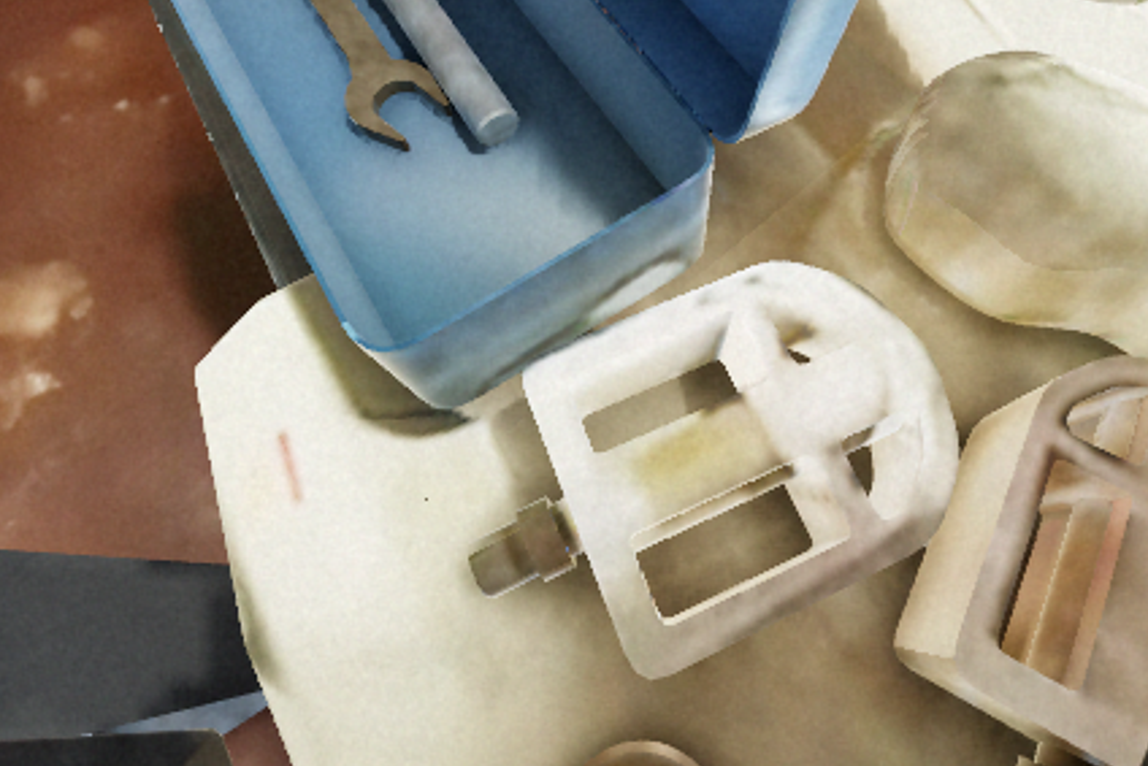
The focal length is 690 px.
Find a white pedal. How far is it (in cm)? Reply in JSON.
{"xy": [854, 399], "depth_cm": 14.0}
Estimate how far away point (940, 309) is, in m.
0.19
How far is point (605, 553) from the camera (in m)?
0.13
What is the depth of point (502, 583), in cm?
14.1
